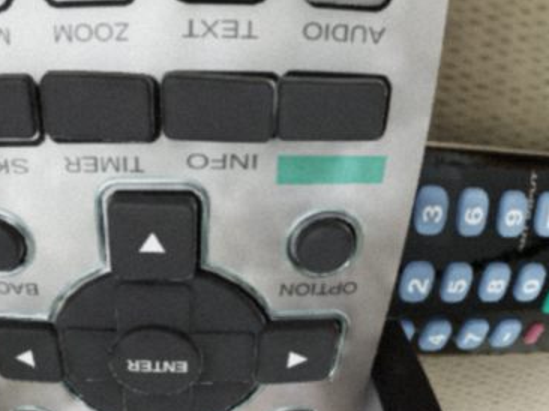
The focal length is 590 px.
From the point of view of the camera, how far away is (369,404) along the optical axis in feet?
0.226

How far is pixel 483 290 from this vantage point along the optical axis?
108 mm

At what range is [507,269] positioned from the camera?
0.106 m

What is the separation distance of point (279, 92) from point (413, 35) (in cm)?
1.3

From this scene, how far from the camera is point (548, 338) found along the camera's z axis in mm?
122

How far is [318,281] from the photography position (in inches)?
2.34

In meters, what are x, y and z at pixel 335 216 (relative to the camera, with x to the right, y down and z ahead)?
(0.006, 0.001, 0.056)

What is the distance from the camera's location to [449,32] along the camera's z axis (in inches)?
4.18

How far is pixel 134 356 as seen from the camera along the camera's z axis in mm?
58

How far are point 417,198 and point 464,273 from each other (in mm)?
18

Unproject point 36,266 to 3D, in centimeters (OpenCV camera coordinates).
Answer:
(-2.3, 0.6, 5.4)

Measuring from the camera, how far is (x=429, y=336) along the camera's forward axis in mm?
113

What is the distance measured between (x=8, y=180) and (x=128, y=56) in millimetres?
16

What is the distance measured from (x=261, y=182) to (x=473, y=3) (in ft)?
0.242
